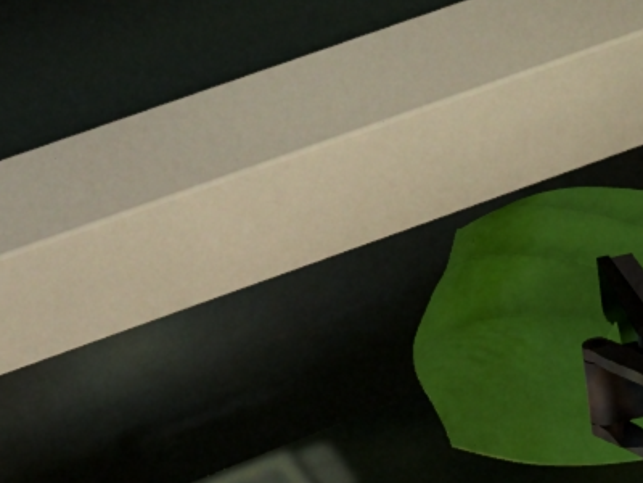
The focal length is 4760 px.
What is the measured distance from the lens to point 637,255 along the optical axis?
159.2 cm

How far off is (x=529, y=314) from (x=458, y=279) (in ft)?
0.100

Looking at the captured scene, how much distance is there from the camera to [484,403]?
1.563 meters

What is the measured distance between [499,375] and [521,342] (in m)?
0.014

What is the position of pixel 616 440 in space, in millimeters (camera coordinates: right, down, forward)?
(93, 63, 1506)

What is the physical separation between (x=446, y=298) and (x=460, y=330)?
19mm

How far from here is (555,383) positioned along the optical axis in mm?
1557

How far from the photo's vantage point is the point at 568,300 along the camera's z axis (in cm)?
158.2

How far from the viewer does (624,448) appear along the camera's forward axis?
1.503 metres

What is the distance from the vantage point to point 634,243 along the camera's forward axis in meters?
1.593

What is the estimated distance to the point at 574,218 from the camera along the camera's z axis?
5.257 ft

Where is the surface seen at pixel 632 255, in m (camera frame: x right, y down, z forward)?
(0.103, 0.005, 1.571)

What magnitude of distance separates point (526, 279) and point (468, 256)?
3.5 cm

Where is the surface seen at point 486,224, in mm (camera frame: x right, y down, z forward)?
(56, -6, 1617)

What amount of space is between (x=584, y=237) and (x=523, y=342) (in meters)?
0.053

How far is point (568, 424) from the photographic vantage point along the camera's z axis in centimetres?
155.6

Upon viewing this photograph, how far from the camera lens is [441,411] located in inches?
62.16

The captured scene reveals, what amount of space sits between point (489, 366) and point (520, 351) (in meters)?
0.011
